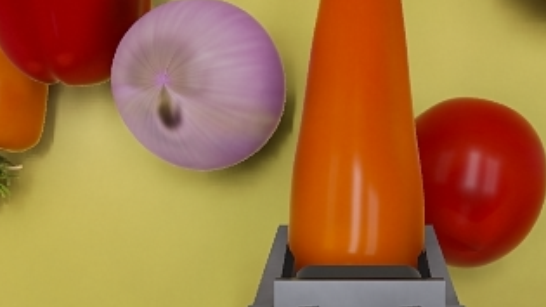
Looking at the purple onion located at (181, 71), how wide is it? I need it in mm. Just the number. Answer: 78
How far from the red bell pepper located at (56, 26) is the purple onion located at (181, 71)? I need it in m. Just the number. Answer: 0.066
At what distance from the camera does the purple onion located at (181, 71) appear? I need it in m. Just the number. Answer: 0.233
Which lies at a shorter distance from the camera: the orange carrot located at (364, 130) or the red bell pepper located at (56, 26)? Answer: orange carrot
